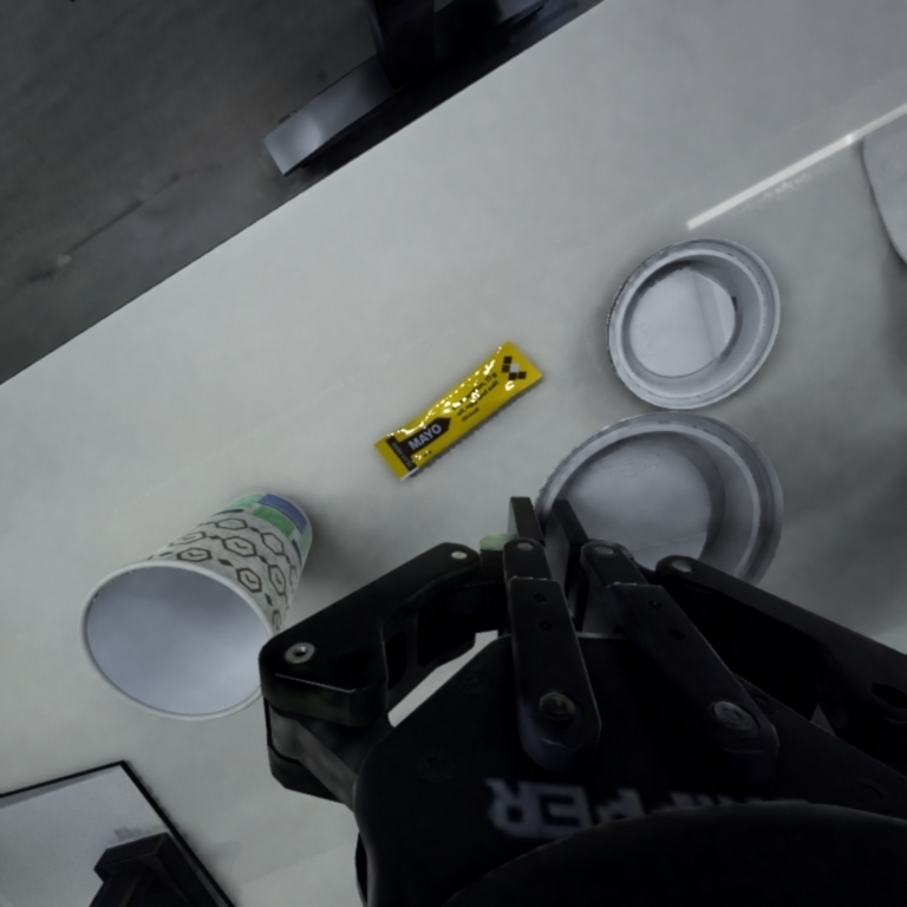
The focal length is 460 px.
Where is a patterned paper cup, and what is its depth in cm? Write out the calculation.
Position in the image: (162, 661)
Endpoints: (170, 543), (259, 697)
Size in pixels = sqrt((259 - 170)^2 + (697 - 543)^2) = 178 px
Actual size: about 8.6 cm
Depth = focal length * actual size / size in pixels = 460 * 8.6 / 178 = 22.2 cm
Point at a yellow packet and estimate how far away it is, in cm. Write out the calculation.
Position in the image: (511, 366)
Endpoints: (388, 463), (525, 357)
Size in pixels = sqrt((525 - 388)^2 + (463 - 357)^2) = 173 px
Actual size: about 11.0 cm
Depth = focal length * actual size / size in pixels = 460 * 11.0 / 173 = 29.2 cm
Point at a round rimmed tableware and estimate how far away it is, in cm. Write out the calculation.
Position in the image: (658, 346)
Endpoints: (639, 268), (749, 378)
Size in pixels = sqrt((749 - 639)^2 + (378 - 268)^2) = 156 px
Actual size: about 9.1 cm
Depth = focal length * actual size / size in pixels = 460 * 9.1 / 156 = 26.8 cm
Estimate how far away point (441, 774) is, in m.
0.064
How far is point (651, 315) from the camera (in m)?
0.268
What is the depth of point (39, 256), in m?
1.044
